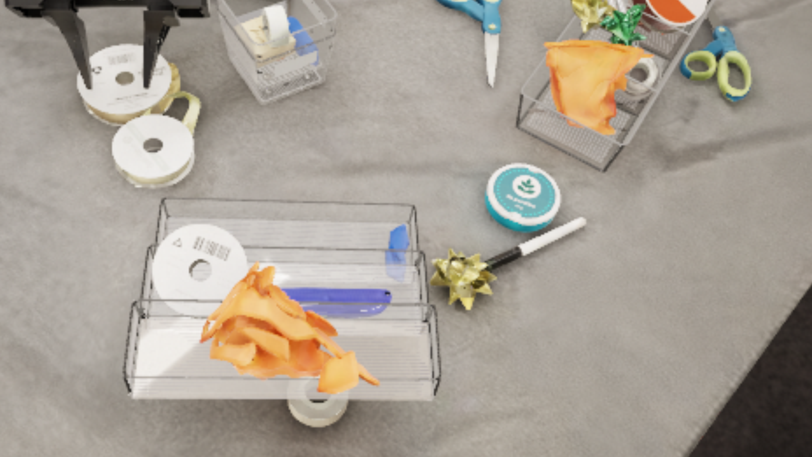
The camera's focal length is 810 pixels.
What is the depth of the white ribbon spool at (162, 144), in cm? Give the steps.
Actual size ≈ 10.0 cm
Edges: (119, 174), (195, 123)
Apparent size = √((195 − 119)² + (174 − 123)²) = 92 px
Distance = focal length × actual size ÷ apparent size = 810 × 10.0 ÷ 92 = 88.0 cm
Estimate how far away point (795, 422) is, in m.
1.583
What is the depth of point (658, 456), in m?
0.750
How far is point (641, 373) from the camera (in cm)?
79.0
